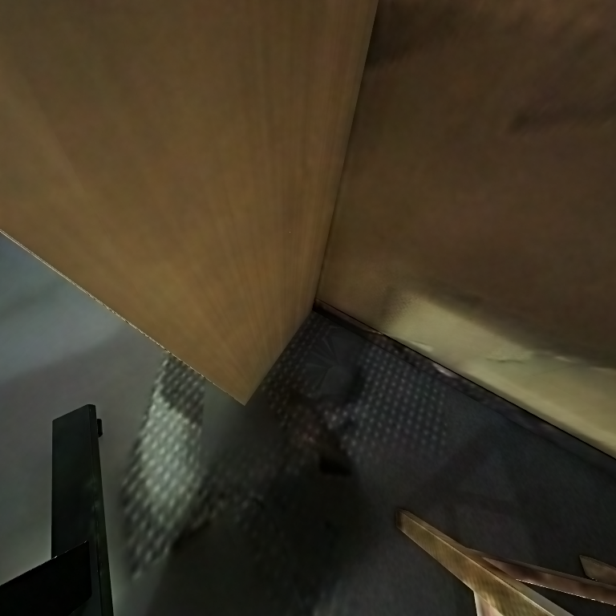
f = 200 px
Seen from the camera, which is farther off, the spot at (x=589, y=562) or the spot at (x=500, y=606)?
A) the spot at (x=500, y=606)
B) the spot at (x=589, y=562)
B
What's the z-distance of the wooden seat at (x=498, y=601) from the camera?
A) 25.3 cm
B) 17.7 cm
A
Which of the spot at (x=492, y=594) or the spot at (x=468, y=560) is the shorter distance from the camera?
A) the spot at (x=468, y=560)
B) the spot at (x=492, y=594)
B
What's the z-distance of the spot at (x=608, y=573) from the camera?
A) 65.4 cm
B) 44.2 cm
B
How far does the camera sit from the spot at (x=573, y=577)?
A) 21.9 cm
B) 89.7 cm
C) 56.0 cm
D) 35.0 cm
D
